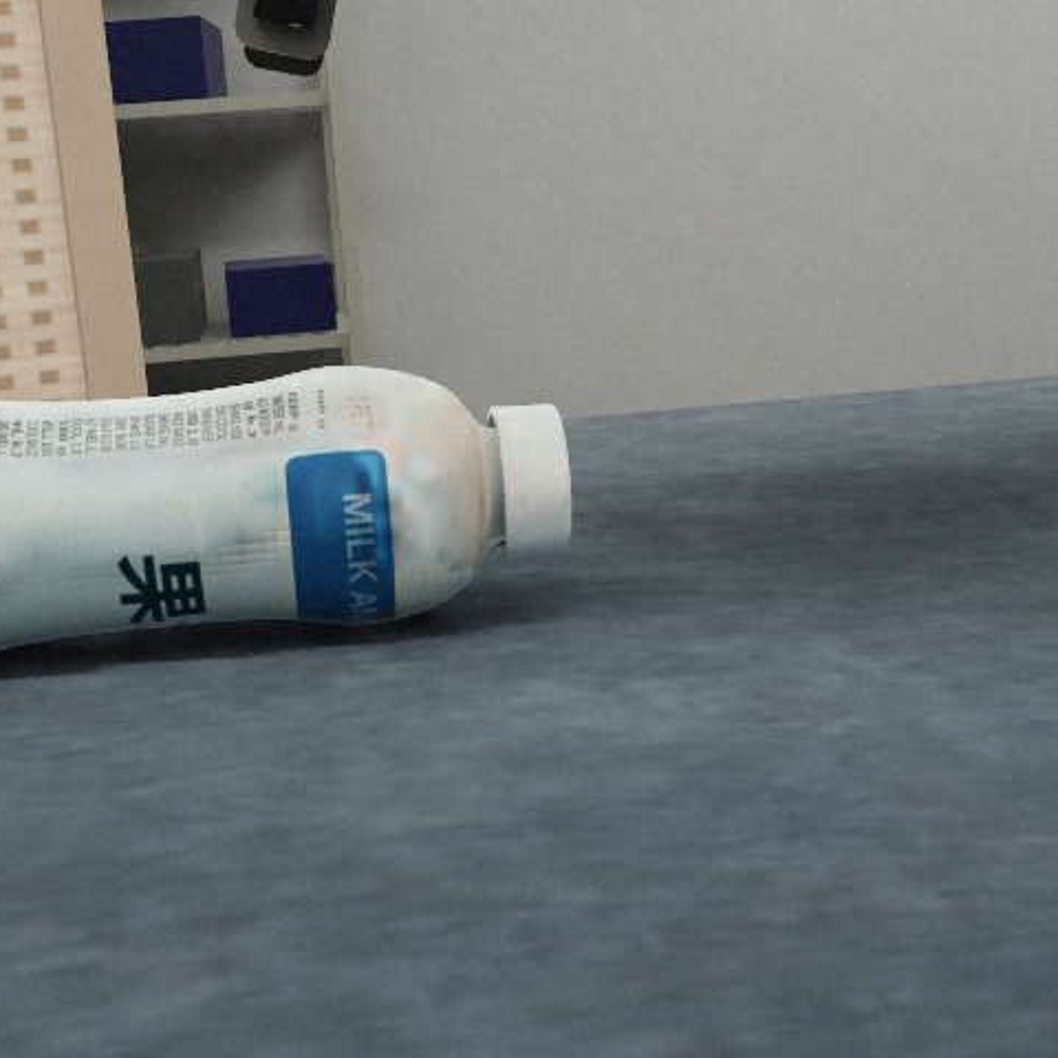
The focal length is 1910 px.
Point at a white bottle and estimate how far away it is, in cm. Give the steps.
Pixel: (342, 519)
Opposite edges: (188, 392), (204, 623)
Size in the image = √((204 - 188)² + (623 - 392)²) = 232 px
Actual size ≈ 6.0 cm
Distance from the camera = focal length · actual size / size in the image = 1910 · 6.0 / 232 = 49.4 cm
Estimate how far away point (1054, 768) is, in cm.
36.1
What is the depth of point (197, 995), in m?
0.290
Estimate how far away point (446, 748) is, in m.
0.400
